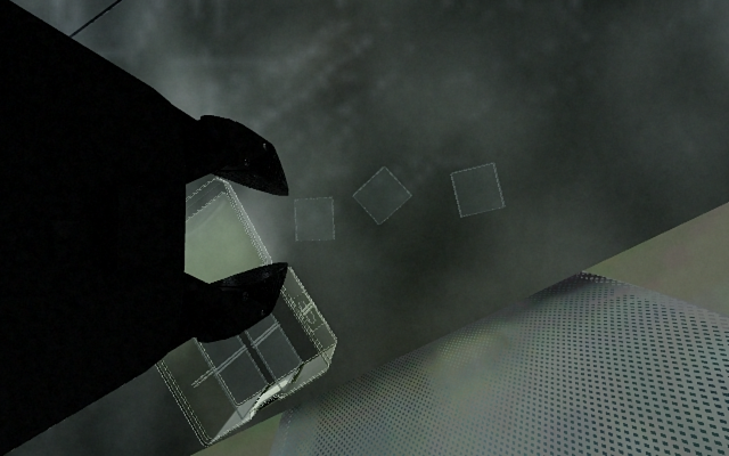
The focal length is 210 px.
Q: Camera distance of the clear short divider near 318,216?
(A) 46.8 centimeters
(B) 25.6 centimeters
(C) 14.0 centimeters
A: (B) 25.6 centimeters
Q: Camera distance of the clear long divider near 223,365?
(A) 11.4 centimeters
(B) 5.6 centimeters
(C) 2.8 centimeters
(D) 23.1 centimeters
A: (D) 23.1 centimeters
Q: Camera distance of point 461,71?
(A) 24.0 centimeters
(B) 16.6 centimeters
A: (A) 24.0 centimeters
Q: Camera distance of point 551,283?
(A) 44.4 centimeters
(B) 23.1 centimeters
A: (B) 23.1 centimeters
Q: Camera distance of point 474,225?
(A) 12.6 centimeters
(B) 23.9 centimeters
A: (B) 23.9 centimeters
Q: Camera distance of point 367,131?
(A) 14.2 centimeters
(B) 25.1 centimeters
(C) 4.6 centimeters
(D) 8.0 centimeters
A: (B) 25.1 centimeters
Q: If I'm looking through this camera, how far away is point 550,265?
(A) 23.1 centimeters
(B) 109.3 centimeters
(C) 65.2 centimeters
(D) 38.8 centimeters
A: (A) 23.1 centimeters
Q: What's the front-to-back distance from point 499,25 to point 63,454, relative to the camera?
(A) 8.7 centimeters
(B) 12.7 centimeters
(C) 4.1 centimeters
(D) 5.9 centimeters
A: (D) 5.9 centimeters
